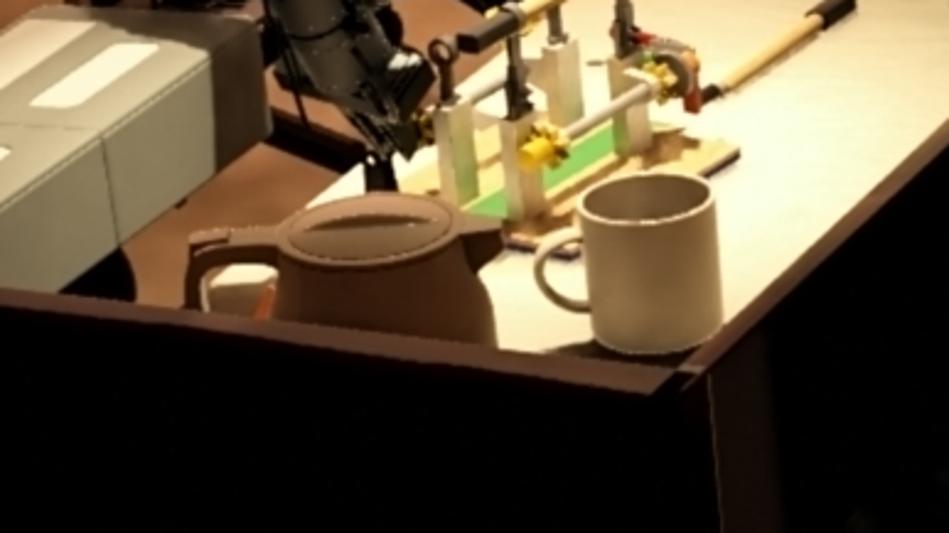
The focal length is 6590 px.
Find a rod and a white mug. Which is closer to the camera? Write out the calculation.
Rod: pixel (842, 1), depth ≈ 473.6 cm
White mug: pixel (674, 219), depth ≈ 416.6 cm
Depths: 416.6 < 473.6
Closer to the camera: white mug
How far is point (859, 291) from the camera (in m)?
3.980
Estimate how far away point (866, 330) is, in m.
3.995
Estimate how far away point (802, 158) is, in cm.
449.7
